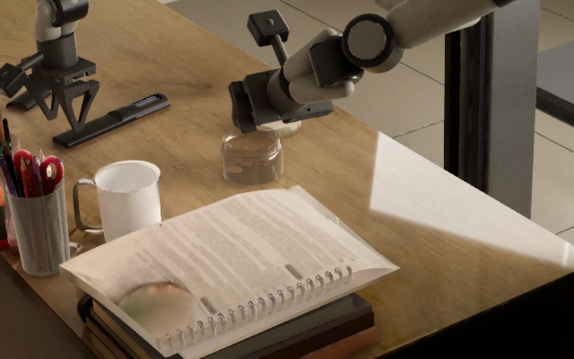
- What is the distance between the camera and the white mug at 123,198?
- 178 centimeters
- How long would a straight line from point 82,16 to the red scissors at 47,186 be?
- 36 centimeters
- For the log: distance between point 449,208 and the clear coin jar at 247,154?
- 29 centimeters
- How far off is the translucent pen cup at 39,258 from whoever took this picture?
- 178 centimeters
- Looking at this photo, is the white spiral booklet at 239,245 farther from the camera than the clear coin jar at 247,154?
- no
- what's the real distance the white mug at 123,198 to the translucent pen cup at 39,258
- 13 centimeters
- which one closer to camera, point 21,93 or the red scissors at 47,186?
- the red scissors at 47,186
- Give the depth of the book at 275,331 relative to the camera.
- 155 centimeters
